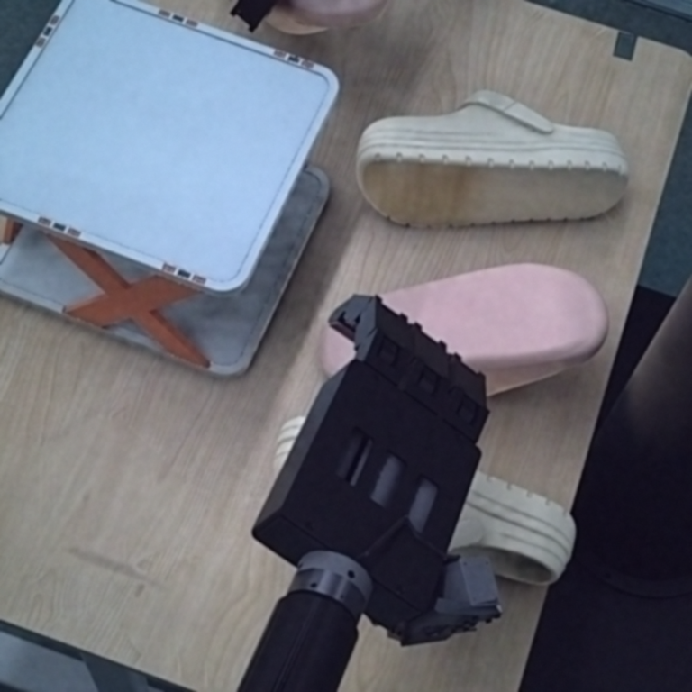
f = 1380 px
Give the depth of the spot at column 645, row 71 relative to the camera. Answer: About 1.45 metres from the camera.
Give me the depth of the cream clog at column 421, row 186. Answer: Looks like 1.29 metres.
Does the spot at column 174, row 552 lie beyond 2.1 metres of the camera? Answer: no
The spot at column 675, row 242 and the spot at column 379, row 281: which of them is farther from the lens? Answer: The spot at column 675, row 242.
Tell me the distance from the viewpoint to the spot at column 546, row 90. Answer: 1.43 metres, roughly.
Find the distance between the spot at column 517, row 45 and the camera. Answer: Its depth is about 1.45 metres.
